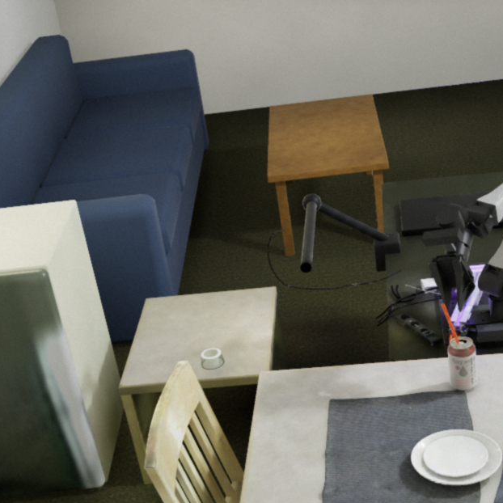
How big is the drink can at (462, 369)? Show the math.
Physical size ~ 13.0 cm
Opposite edges: (461, 336), (463, 390)
Apparent size = sqrt((463 - 461)**2 + (390 - 336)**2) = 54 px
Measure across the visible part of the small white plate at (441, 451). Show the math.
Physical size ~ 13.9 cm
Opposite edges: (423, 456), (487, 456)
Apparent size = 487 - 423 = 64 px
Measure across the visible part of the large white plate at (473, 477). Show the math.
Physical size ~ 19.6 cm
Opposite edges: (410, 457), (502, 457)
Apparent size = 502 - 410 = 92 px
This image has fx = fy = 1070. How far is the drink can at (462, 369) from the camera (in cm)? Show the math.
Depth = focal length * physical size / apparent size = 1070 * 13.0 / 54 = 257.6 cm
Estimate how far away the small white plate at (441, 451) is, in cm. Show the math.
Depth = focal length * physical size / apparent size = 1070 * 13.9 / 64 = 232.4 cm
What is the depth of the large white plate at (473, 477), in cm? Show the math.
Depth = focal length * physical size / apparent size = 1070 * 19.6 / 92 = 228.0 cm
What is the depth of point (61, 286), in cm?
338.5
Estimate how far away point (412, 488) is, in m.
2.285
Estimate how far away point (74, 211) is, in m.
3.669
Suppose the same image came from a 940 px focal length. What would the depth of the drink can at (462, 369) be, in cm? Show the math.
Depth = focal length * physical size / apparent size = 940 * 13.0 / 54 = 226.3 cm
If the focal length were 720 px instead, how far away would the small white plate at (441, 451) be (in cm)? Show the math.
Depth = focal length * physical size / apparent size = 720 * 13.9 / 64 = 156.4 cm
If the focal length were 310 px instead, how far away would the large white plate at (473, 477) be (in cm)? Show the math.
Depth = focal length * physical size / apparent size = 310 * 19.6 / 92 = 66.0 cm
